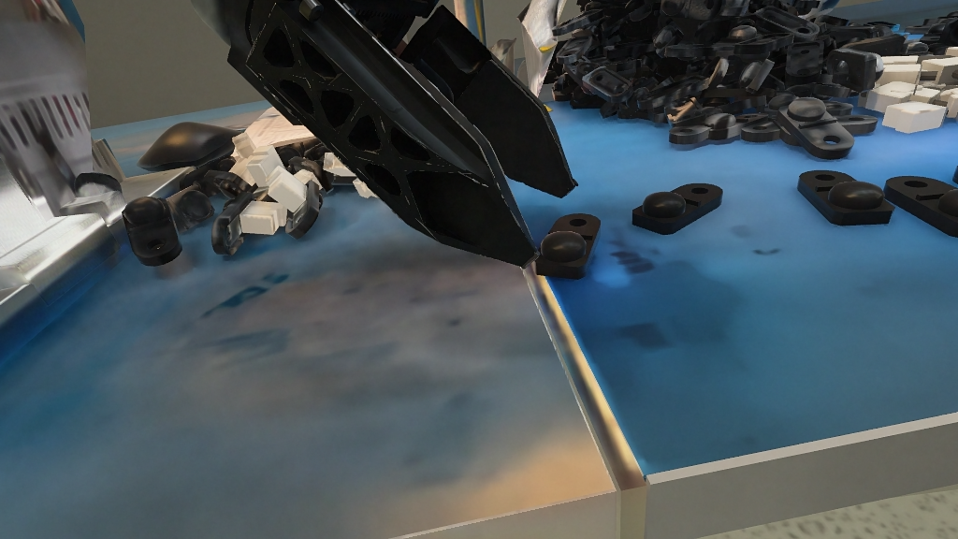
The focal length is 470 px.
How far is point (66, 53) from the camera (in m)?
0.252
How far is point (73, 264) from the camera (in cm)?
21.0
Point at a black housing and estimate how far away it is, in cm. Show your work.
Location: (555, 256)
Opposite edges: (544, 237), (593, 255)
Apparent size = sqrt((593 - 544)**2 + (255 - 237)**2) = 52 px
Real size ~ 2.0 cm
Distance = focal length * real size / apparent size = 470 * 2.0 / 52 = 18.1 cm
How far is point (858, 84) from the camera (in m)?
0.267
